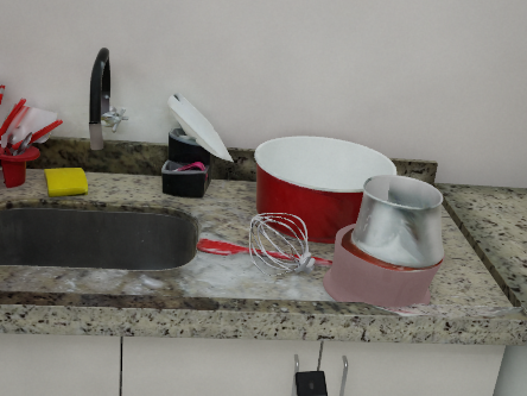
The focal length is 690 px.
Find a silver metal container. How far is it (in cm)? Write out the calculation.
Location: (394, 207)
Opposite edges: (359, 210), (441, 230)
Size in the image = sqrt((441 - 359)^2 + (230 - 210)^2) = 84 px
Actual size ≈ 15.0 cm
Depth = focal length * actual size / size in the image = 690 * 15.0 / 84 = 123.2 cm
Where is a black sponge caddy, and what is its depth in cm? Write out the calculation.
Location: (183, 180)
Opposite edges: (182, 197), (192, 136)
Size in the image = sqrt((192 - 182)^2 + (197 - 136)^2) = 62 px
Actual size ≈ 13.8 cm
Depth = focal length * actual size / size in the image = 690 * 13.8 / 62 = 153.6 cm
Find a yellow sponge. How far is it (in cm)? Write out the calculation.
Location: (68, 183)
Opposite edges: (46, 183), (86, 181)
Size in the image = sqrt((86 - 46)^2 + (183 - 181)^2) = 40 px
Actual size ≈ 8.3 cm
Depth = focal length * actual size / size in the image = 690 * 8.3 / 40 = 143.2 cm
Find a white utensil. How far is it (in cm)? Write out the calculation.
Location: (186, 119)
Opposite edges: (168, 98), (231, 161)
Size in the image = sqrt((231 - 168)^2 + (161 - 98)^2) = 89 px
Actual size ≈ 19.9 cm
Depth = focal length * actual size / size in the image = 690 * 19.9 / 89 = 154.3 cm
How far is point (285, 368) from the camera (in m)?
1.263
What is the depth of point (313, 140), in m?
1.642
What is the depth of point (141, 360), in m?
1.221
